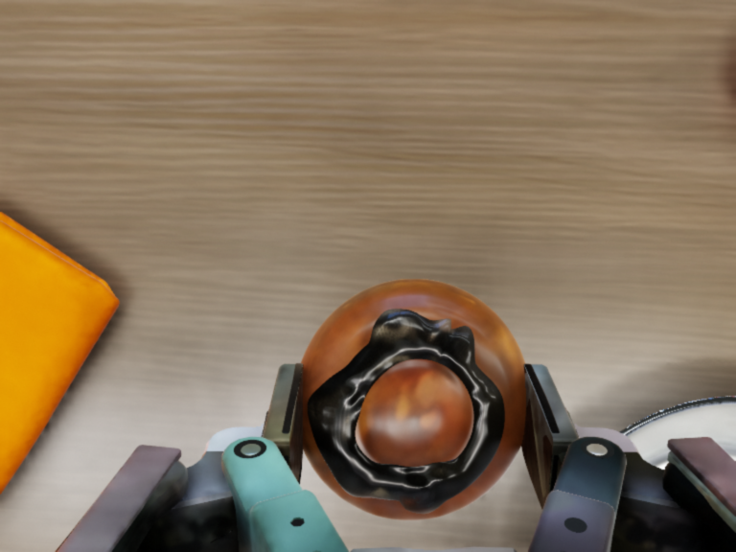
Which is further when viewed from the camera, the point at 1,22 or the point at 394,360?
the point at 1,22

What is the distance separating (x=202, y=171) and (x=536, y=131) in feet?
0.403

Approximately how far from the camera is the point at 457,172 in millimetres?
270

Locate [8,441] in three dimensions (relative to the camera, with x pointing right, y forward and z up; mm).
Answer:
(-132, 271, -61)

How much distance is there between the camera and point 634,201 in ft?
0.880

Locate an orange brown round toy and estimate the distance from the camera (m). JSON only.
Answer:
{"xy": [428, 374], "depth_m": 0.184}

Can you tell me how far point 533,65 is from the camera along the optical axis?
26.6 cm

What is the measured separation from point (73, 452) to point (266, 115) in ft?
0.488

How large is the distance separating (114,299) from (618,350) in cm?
18.6

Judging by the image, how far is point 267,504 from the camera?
0.132m

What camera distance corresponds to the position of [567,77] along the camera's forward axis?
0.266m

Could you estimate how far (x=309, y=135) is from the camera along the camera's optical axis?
271mm

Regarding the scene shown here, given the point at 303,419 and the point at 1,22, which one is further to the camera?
the point at 1,22

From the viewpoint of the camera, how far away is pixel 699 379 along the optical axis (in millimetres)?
273

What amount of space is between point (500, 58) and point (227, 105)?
0.100 m

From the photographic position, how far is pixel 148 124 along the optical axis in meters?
0.274

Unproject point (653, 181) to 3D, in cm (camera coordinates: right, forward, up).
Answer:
(10.3, 26.7, 3.4)
